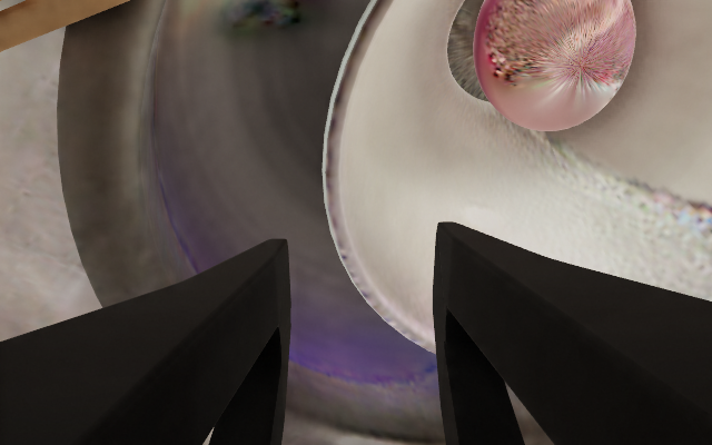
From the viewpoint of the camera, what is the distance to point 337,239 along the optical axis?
15.0cm

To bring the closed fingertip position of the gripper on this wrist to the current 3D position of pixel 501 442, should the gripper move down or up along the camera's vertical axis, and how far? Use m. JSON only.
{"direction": "down", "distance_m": 0.019}

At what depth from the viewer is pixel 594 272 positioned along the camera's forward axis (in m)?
0.064

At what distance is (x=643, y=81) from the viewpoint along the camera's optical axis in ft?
0.673

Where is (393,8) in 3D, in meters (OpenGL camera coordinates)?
(0.007, 0.039, -0.131)

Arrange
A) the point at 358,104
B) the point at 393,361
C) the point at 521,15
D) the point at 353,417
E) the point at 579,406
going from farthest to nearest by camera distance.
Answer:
1. the point at 393,361
2. the point at 353,417
3. the point at 521,15
4. the point at 358,104
5. the point at 579,406

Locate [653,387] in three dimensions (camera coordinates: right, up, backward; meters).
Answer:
(0.014, -0.008, -0.035)

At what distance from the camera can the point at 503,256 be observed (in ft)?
0.237

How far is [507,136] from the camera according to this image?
0.702 feet

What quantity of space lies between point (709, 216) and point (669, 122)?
2.8 cm

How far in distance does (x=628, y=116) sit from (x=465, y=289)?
150 millimetres

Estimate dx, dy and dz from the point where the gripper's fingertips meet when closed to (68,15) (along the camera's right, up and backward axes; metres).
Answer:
(-0.044, 0.038, -0.001)

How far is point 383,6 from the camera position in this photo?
12.4 centimetres

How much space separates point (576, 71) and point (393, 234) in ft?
0.203

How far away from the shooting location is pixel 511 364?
0.061 m

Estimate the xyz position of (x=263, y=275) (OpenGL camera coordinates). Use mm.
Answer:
(-10, -6, -81)

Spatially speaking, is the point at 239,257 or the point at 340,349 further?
the point at 340,349

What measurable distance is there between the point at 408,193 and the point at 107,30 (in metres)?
0.090

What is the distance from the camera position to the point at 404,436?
201 mm

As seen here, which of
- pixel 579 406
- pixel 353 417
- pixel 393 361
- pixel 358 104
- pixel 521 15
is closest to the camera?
pixel 579 406

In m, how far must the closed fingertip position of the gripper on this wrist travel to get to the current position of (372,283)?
0.053

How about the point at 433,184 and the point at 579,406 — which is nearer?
the point at 579,406

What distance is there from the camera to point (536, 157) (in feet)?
0.704

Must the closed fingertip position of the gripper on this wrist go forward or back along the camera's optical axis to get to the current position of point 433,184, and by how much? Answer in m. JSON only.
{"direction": "forward", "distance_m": 0.089}

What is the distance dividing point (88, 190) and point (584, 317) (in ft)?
0.348

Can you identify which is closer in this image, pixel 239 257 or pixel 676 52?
pixel 239 257

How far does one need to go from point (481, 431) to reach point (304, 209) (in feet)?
0.480
